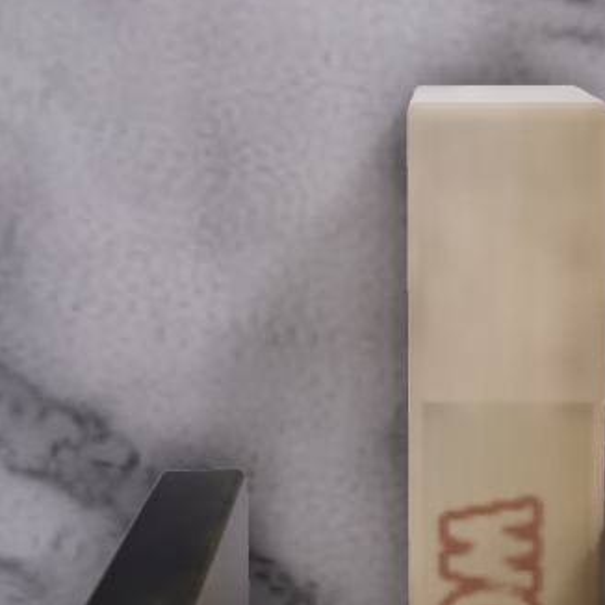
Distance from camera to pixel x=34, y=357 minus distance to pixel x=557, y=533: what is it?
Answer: 2.8 cm
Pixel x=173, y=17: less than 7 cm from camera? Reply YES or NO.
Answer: NO
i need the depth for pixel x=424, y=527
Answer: 10.7 cm
